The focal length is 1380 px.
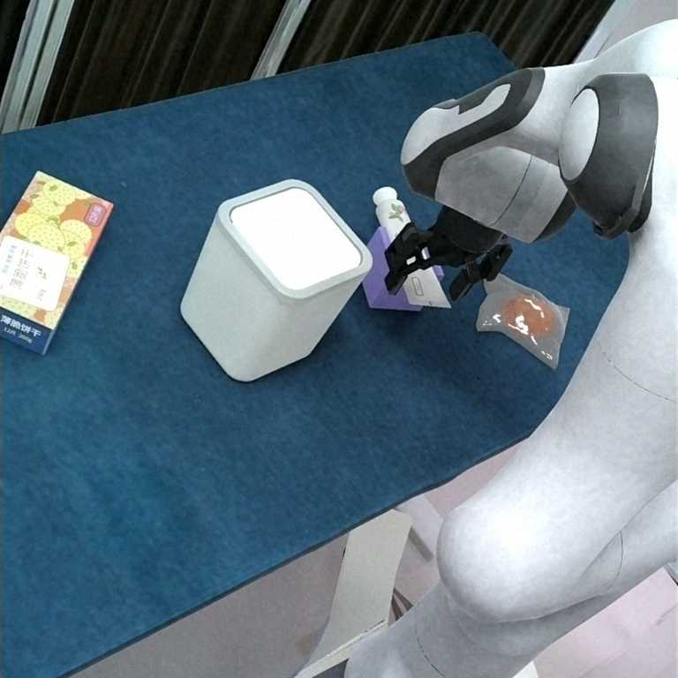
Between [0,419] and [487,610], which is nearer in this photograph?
[487,610]

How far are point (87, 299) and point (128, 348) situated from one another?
75 millimetres

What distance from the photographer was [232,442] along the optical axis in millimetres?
1498

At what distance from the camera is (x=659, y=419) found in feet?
3.29

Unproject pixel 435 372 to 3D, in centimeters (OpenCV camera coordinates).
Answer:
(11.8, 4.1, 168.4)

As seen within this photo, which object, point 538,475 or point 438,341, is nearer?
point 538,475

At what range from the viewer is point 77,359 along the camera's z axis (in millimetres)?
1484

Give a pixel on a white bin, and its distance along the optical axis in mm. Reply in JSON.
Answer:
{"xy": [281, 275], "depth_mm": 1441}

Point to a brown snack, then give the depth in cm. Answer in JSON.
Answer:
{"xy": [524, 311], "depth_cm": 177.4}

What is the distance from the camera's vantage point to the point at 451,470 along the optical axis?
5.244 feet

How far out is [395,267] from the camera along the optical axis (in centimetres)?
157.9

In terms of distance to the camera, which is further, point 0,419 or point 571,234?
point 571,234

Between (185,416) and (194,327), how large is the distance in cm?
11.6

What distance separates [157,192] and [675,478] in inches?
33.13

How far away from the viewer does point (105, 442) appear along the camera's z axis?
1433 millimetres

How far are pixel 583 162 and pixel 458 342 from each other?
760 mm

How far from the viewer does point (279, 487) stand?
58.49 inches

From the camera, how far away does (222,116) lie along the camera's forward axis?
1.82m

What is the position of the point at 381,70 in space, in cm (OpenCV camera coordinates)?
(6.2, -39.2, 202.0)
